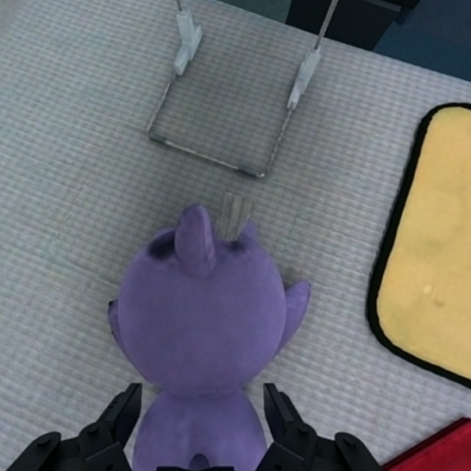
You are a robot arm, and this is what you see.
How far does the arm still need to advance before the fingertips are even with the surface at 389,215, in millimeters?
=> 44 mm.
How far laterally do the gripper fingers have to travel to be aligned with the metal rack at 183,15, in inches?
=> Left: 0.9 in.
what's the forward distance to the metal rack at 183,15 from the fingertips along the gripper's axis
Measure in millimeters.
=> 11 mm.
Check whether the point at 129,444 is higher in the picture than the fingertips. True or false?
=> False.
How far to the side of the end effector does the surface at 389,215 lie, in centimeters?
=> Right: 19.4 cm.
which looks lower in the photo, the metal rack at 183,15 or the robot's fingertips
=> The robot's fingertips.
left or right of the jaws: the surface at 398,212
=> Right.
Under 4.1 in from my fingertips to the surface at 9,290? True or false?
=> False.
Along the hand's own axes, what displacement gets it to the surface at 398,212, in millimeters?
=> Right: 197 mm, up: 146 mm and forward: 37 mm.
